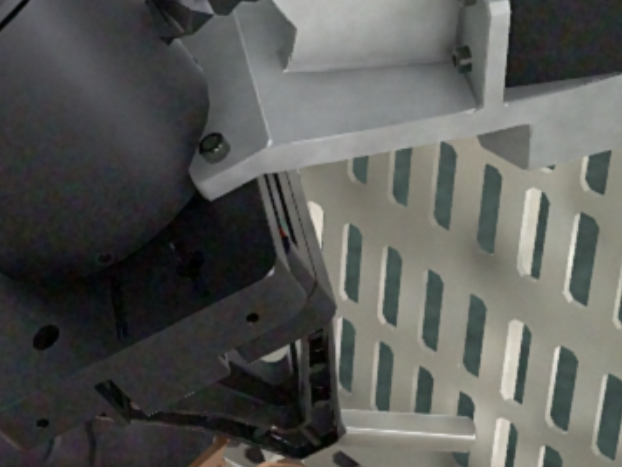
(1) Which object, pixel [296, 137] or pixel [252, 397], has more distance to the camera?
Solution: Pixel [252, 397]
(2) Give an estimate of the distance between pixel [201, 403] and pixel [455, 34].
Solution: 102 millimeters
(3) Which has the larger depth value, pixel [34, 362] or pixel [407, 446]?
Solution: Pixel [407, 446]
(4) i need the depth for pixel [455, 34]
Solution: 342 millimeters
